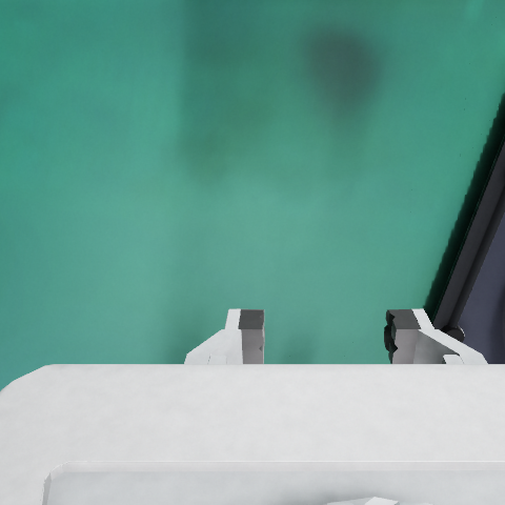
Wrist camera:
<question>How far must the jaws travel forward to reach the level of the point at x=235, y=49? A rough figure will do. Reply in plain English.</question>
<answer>7 cm more.</answer>
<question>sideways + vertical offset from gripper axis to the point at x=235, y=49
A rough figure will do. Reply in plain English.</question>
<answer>You'd go 4 cm to the left and 10 cm up.</answer>
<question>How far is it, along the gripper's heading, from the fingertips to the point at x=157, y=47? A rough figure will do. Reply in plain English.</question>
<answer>Roughly 7 cm ahead of the tips.</answer>
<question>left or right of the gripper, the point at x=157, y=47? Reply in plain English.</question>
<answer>The answer is left.</answer>
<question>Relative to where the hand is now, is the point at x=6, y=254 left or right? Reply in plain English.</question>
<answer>My answer: left.</answer>
